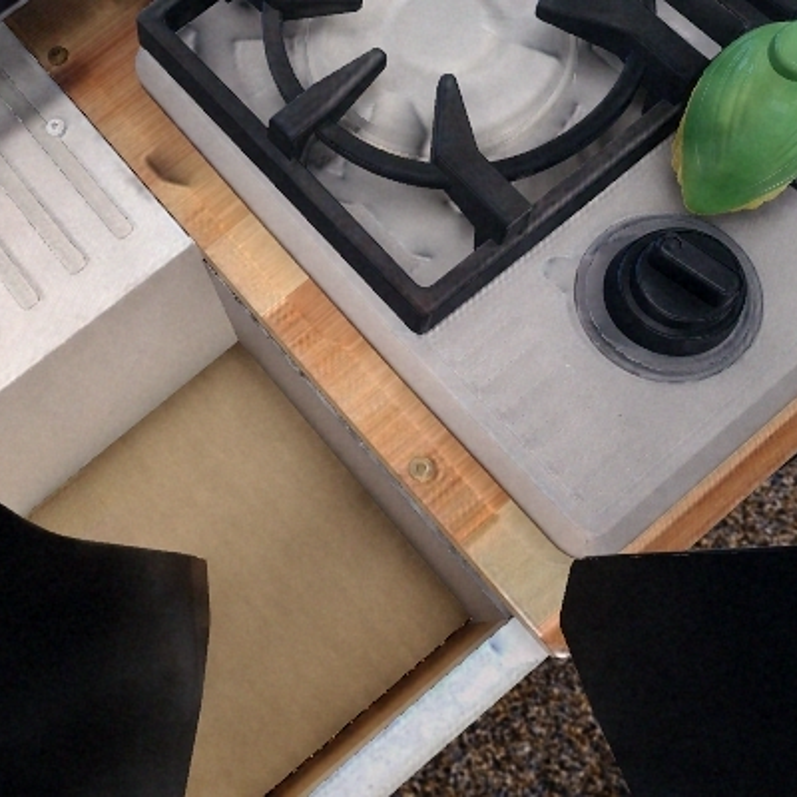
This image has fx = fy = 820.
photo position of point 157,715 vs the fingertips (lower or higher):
Lower
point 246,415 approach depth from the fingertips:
0.20 meters
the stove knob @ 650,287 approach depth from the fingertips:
0.11 meters
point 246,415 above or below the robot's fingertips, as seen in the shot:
Above
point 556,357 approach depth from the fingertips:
0.12 meters
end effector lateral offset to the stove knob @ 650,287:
0.08 meters right
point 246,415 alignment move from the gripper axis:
0.03 meters left, then 0.10 meters down
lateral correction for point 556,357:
Right
